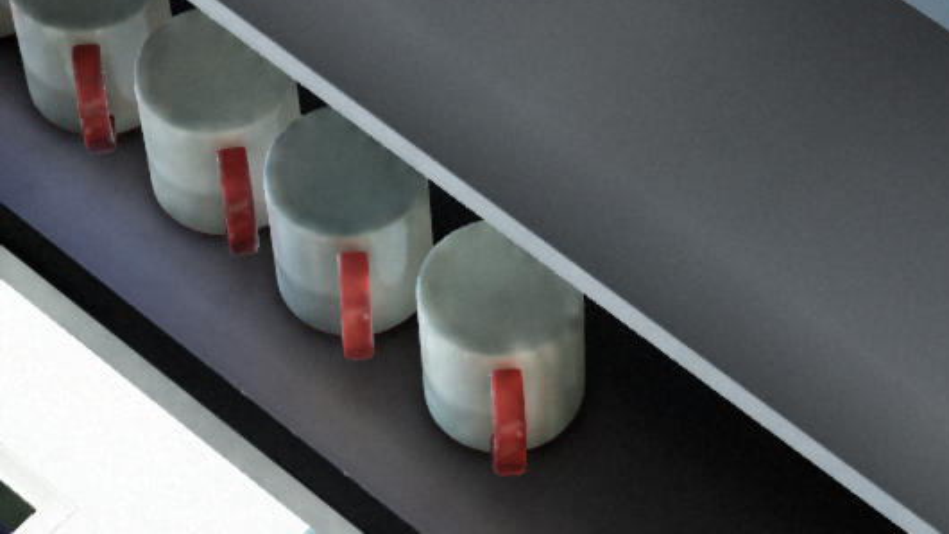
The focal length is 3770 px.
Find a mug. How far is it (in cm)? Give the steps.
Pixel: (532, 335)
Opposite edges: (420, 350), (583, 346)
Size in pixels = √((583 - 420)² + (350 - 346)²) = 163 px
Actual size ≈ 8.1 cm
Depth = focal length × actual size / size in pixels = 3770 × 8.1 / 163 = 187.3 cm
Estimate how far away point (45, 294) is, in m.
1.98
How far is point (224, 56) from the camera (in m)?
1.93
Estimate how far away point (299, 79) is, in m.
1.62
